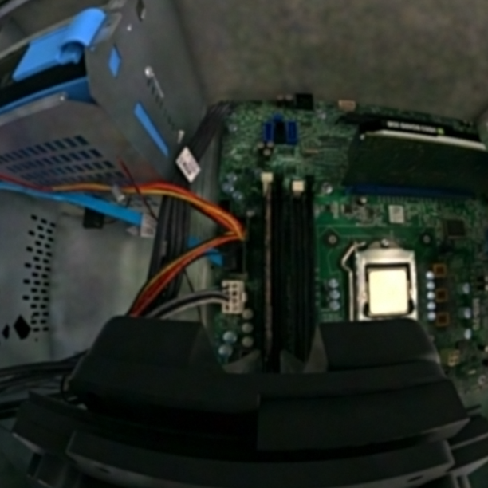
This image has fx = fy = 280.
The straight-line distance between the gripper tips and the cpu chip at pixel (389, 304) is 9 cm.
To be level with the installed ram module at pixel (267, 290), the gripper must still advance 2 cm.
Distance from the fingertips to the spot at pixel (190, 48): 21 cm.
